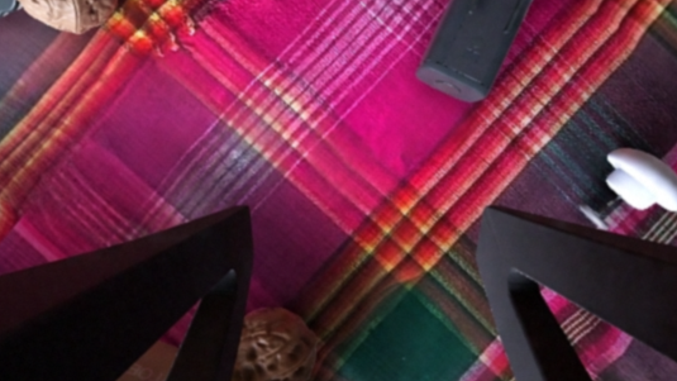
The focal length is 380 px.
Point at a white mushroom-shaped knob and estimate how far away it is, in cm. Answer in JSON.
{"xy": [638, 190], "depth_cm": 13.1}
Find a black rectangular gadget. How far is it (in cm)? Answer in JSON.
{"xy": [454, 51], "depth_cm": 12.5}
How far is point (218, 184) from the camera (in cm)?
14.6
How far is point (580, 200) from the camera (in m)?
0.149
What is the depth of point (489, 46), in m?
0.125
